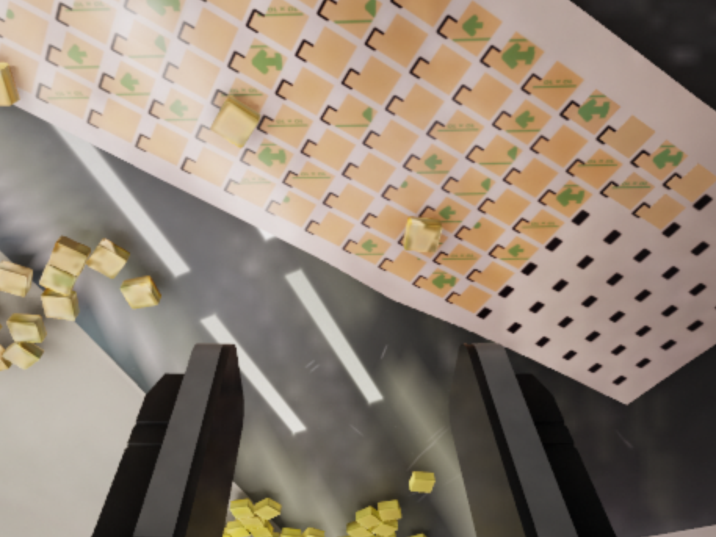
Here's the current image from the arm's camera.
true distance the yellow block near 415,240 to the spot at 643,94 (inches) = 3.0
range to the yellow block near 415,240 (inches) = 6.9
the spot at 459,368 ↔ the spot at 254,97 distance (inches) = 3.8
front-most of the spot at 459,368, the spot at 643,94 = spot at 459,368
the spot at 52,307 depth (from camera) (inches) = 7.5
range to the spot at 359,230 (inches) = 7.0
